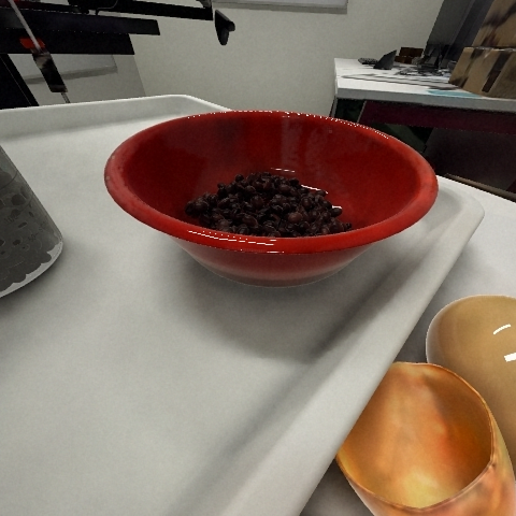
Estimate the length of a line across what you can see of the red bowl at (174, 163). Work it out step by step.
Physical span: about 12.1 cm
Edges: (108, 193), (433, 205)
Span in the image = sqrt((433 - 108)^2 + (205 - 193)^2) = 325 px
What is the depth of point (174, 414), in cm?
8.0
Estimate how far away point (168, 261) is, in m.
0.133
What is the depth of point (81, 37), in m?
0.377
